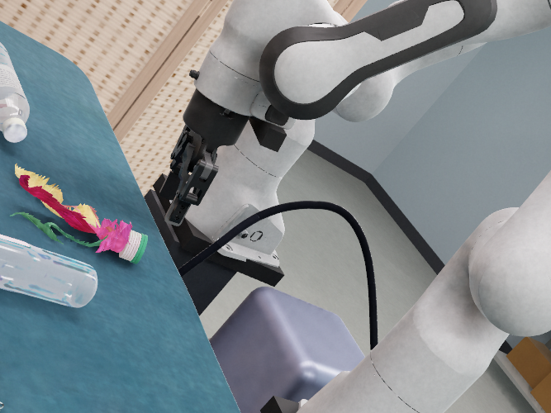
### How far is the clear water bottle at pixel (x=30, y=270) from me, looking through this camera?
I'd say 91.7 cm.

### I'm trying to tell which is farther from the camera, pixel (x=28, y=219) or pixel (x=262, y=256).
Pixel (x=262, y=256).

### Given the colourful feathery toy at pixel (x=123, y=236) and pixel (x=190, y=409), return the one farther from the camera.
It would be the colourful feathery toy at pixel (x=123, y=236).

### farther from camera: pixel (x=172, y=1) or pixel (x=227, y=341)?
Pixel (x=172, y=1) is deeper.

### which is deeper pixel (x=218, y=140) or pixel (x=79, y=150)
Pixel (x=79, y=150) is more distant.

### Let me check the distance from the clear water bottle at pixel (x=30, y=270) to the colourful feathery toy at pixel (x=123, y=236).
Approximately 24.3 cm.

